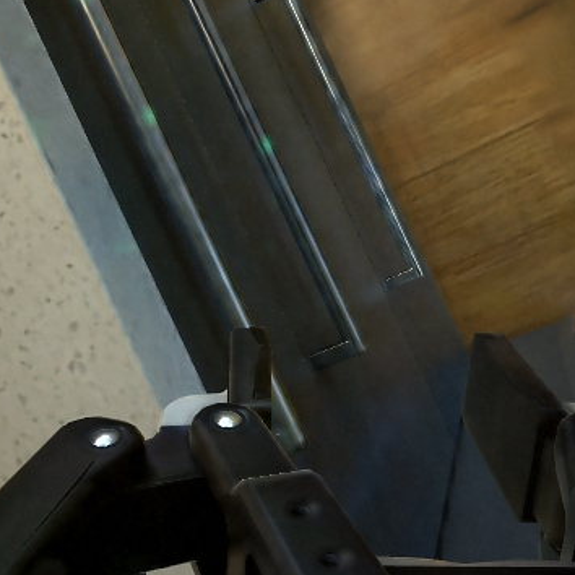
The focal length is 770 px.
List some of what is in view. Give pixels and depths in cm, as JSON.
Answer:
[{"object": "drawer", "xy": [402, 289], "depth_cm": 84.4}]

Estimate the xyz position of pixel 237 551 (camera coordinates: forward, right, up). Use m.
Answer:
(0.100, -0.006, -0.034)

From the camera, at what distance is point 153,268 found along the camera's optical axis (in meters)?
0.349

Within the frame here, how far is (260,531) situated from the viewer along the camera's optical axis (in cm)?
9.2

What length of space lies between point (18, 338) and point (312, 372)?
242 mm

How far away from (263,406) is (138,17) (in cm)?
38.4

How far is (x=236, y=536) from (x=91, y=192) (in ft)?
0.685

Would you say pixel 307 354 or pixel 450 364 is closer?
pixel 307 354

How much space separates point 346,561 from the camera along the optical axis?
86mm

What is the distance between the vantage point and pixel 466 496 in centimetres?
66.8

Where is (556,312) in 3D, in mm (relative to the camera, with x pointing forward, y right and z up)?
(1098, 373, -34)

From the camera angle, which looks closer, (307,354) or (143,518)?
(143,518)

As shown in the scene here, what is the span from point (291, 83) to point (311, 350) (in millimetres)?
359

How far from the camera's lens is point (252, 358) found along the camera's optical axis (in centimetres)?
14.7

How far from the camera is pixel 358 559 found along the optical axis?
87mm

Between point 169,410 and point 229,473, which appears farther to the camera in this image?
point 169,410

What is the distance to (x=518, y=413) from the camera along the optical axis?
14.3 centimetres

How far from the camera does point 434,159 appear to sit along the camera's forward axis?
1.104m
